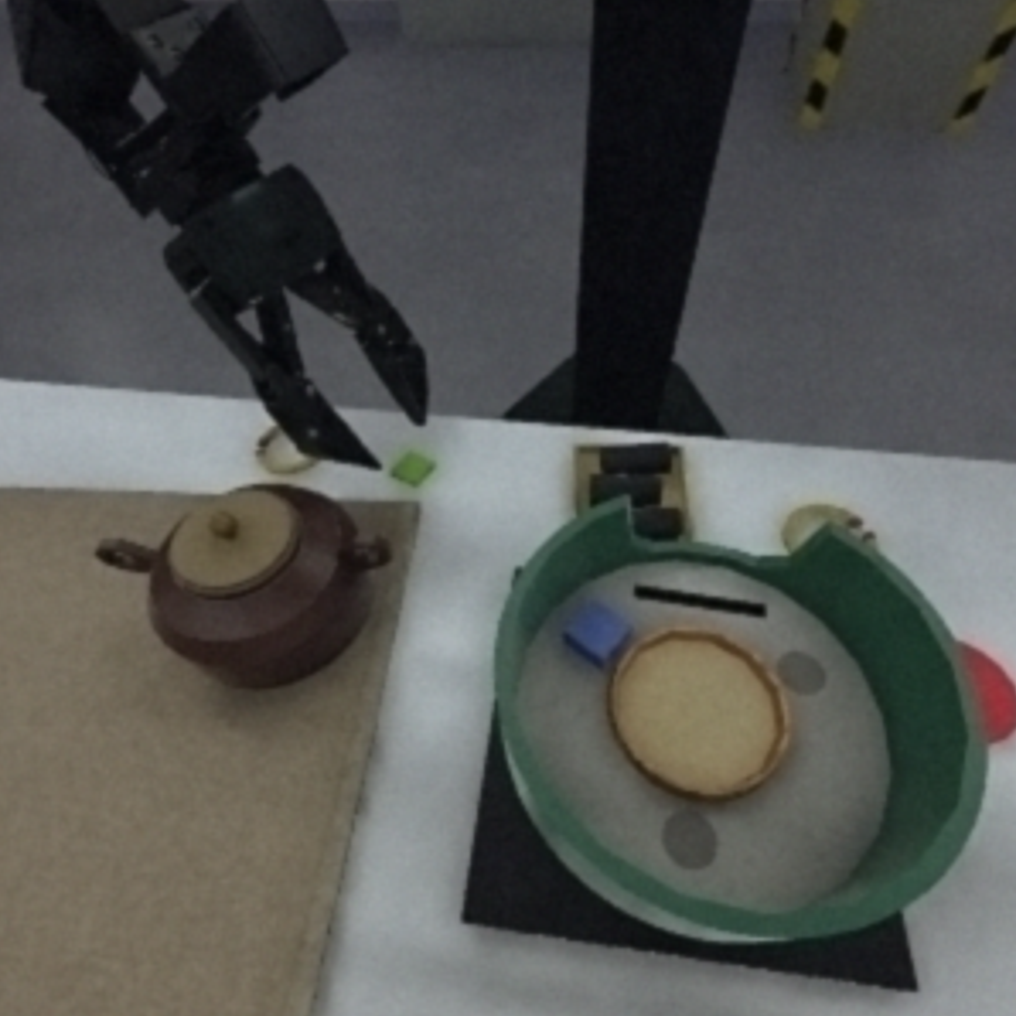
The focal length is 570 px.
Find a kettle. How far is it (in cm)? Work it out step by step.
Position in the image: (243, 615)
Endpoints: (153, 629), (386, 538)
Span in the image = sqrt((386 - 153)**2 + (629 - 538)**2) = 250 px
Real span ~ 12.5 cm
Depth = focal length * real span / span in the image = 570 * 12.5 / 250 = 28.5 cm
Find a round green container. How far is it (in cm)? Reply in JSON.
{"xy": [802, 843], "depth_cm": 22.7}
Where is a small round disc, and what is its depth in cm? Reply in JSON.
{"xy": [690, 721], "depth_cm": 25.4}
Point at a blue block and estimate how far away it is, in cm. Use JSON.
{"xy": [608, 632], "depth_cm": 27.1}
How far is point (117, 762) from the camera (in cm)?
29.9
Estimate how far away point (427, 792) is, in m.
0.295
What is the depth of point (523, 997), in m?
0.245
